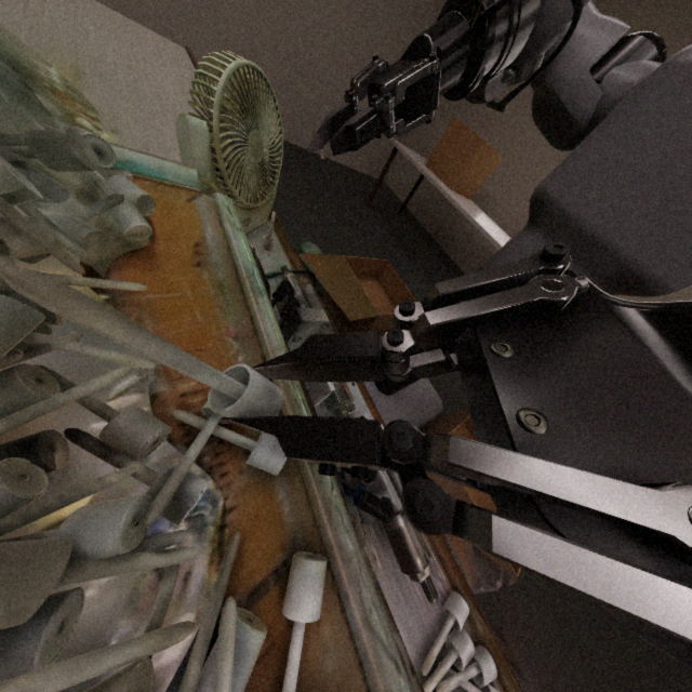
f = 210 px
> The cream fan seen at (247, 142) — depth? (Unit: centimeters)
30.7
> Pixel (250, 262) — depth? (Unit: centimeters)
21.0
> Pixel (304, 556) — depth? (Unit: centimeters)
11.6
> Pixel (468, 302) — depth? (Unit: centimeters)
6.2
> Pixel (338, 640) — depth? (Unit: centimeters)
11.3
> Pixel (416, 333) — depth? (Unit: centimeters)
6.6
